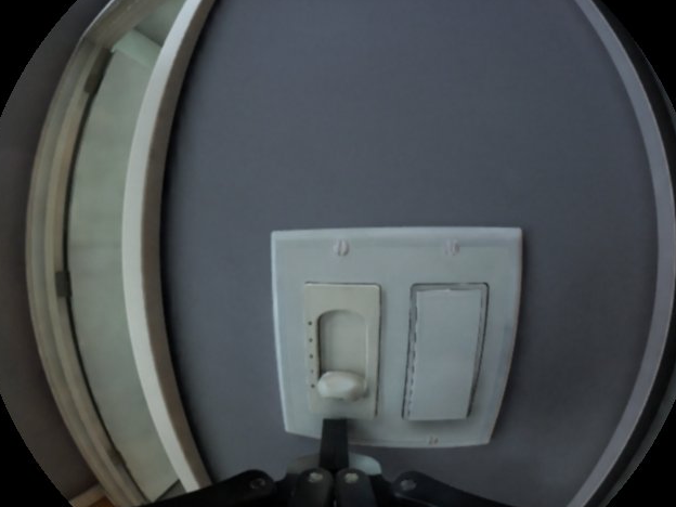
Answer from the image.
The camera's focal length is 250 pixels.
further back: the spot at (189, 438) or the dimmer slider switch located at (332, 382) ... the spot at (189, 438)
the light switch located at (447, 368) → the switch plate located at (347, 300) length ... 5.4 cm
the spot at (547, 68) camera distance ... 8.1 cm
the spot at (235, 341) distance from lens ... 12.6 cm
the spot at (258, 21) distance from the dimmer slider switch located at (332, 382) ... 23.5 cm
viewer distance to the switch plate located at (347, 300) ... 10.3 cm
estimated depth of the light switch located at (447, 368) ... 9.3 cm
